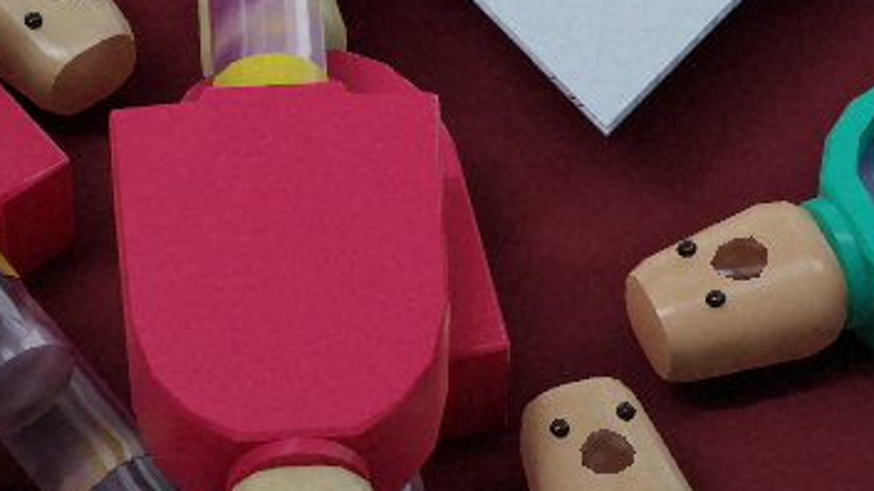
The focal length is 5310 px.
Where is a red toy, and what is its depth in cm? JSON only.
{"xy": [276, 323], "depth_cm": 89.5}
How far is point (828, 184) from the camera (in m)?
0.950
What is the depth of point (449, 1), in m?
1.011
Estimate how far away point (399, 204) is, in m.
0.912
